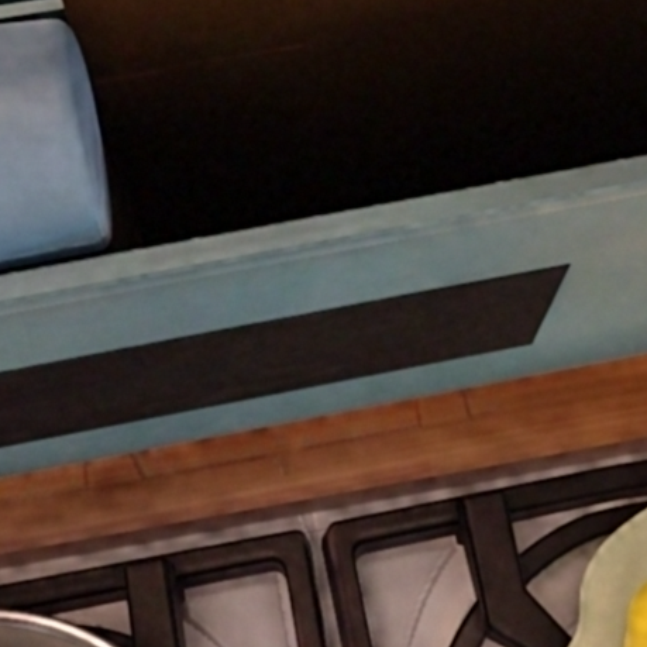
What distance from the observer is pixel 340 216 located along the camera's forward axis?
19.9 cm

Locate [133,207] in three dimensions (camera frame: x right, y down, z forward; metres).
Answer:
(-0.034, -0.020, 0.264)

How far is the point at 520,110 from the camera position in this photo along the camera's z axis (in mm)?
257

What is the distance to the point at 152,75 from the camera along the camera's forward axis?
0.226 meters

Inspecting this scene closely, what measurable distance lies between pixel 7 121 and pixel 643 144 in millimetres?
134

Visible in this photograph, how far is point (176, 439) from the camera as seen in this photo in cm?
30.5

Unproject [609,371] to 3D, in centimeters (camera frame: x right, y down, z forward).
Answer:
(7.2, 1.2, 36.6)

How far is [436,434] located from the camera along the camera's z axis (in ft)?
1.185

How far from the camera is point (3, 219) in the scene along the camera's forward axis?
7.60 inches

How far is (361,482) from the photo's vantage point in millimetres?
357

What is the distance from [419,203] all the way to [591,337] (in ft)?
0.330

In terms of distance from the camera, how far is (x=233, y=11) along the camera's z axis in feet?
0.703

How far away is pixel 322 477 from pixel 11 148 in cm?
18.3

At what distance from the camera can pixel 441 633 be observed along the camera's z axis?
0.332 meters

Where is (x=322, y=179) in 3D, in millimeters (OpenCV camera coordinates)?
(0, -26, 267)
